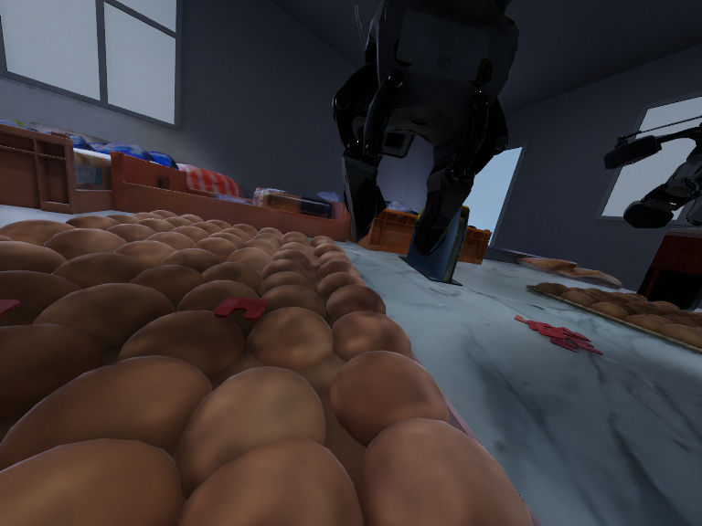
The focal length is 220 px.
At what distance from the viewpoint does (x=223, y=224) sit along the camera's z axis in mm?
378

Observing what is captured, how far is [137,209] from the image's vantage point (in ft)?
1.594

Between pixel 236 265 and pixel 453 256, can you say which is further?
pixel 453 256

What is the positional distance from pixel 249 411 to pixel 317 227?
60.1 centimetres

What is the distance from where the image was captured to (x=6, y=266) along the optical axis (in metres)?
0.129

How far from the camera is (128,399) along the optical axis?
65mm

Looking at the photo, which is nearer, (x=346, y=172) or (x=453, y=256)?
(x=346, y=172)

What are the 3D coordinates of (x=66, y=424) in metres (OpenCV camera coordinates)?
(-0.074, 0.042, 0.058)

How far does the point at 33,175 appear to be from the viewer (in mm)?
351

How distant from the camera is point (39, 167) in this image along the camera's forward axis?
34.5 centimetres

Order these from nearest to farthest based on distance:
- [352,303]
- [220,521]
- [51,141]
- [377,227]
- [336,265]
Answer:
[220,521] → [352,303] → [336,265] → [51,141] → [377,227]

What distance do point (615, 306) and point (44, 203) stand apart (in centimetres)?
97.6

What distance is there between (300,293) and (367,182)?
8.7 cm

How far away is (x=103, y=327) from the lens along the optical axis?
0.323 ft

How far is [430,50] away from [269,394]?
166mm

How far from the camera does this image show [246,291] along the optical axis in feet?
0.485

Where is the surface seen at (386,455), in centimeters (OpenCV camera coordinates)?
(1.0, 5.6, 6.5)
